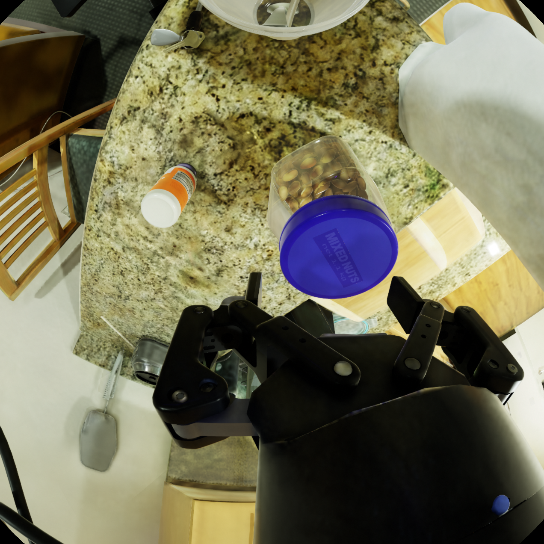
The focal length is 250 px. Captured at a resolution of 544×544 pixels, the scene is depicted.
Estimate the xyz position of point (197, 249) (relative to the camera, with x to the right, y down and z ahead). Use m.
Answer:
(-0.138, -0.042, 0.454)

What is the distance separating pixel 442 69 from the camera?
14.9cm

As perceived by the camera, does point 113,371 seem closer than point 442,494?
No

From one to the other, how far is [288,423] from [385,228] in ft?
0.589

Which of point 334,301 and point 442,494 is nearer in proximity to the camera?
point 442,494

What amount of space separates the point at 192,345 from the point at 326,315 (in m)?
0.679

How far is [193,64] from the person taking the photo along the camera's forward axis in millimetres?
229

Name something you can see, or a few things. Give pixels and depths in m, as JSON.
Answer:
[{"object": "keys", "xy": [194, 18], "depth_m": 0.178}, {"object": "wooden chair", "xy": [84, 140], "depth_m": 0.594}]

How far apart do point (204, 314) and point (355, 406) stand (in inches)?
2.80

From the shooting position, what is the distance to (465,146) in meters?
0.150

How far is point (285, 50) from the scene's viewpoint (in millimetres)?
218

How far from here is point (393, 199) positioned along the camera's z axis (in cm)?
35.8

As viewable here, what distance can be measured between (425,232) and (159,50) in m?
0.601

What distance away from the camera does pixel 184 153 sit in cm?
32.0

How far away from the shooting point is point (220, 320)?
111 millimetres

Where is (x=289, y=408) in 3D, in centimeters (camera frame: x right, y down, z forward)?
(0.5, 4.0, 6.6)

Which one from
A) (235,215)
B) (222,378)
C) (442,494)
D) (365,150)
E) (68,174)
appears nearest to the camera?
(442,494)

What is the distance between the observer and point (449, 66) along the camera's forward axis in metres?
0.140
